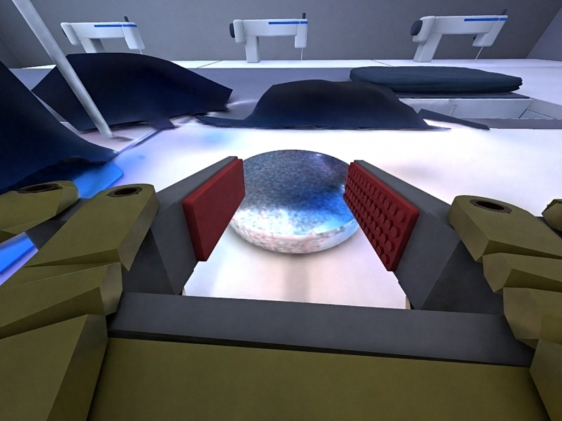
- If you want to line up with the spot at pixel <221, 139>, is it a left or a right move? Answer in a sentence.
- In the photo, the spot at pixel <221, 139> is found to the left of the gripper.
- quick check: the spot at pixel <269, 123> left or right of the tool tip
Answer in a sentence.
- To grasp the spot at pixel <269, 123>, the jaws have to slide left.
- how far is the spot at pixel <312, 207> in front of gripper along the direction its pointing
Answer in a sentence.
- To be level with the spot at pixel <312, 207>, the gripper must still advance 0.046 m.
- to point at the spot at pixel <312, 207> how must the gripper move in left right and up down
Answer in a sentence.
- For the TCP to aim directly at the spot at pixel <312, 207>, the required in-plane correction is 0.018 m right and 0.041 m down.
- Given the gripper's current pointing direction, how far ahead of the fingertips is the spot at pixel <269, 123>? Answer in a sentence.
- Along the tool axis, the spot at pixel <269, 123> sits beyond the tool tip by 0.306 m.
- Please tell me how far I should go up or down in the gripper frame to center on the spot at pixel <269, 123>. Answer in a sentence.
- In the gripper's frame, the spot at pixel <269, 123> sits relative to its pointing line, up or down, at 0.017 m up.
